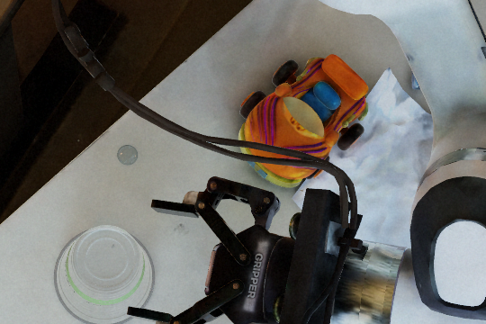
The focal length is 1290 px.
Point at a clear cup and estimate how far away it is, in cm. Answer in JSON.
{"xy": [113, 292], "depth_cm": 105.0}
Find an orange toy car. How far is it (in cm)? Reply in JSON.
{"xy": [325, 103], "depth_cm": 115.7}
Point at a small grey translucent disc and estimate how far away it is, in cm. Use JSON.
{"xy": [129, 154], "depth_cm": 117.2}
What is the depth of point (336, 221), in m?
0.953
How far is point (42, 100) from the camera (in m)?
2.162
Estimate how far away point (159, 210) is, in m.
1.076
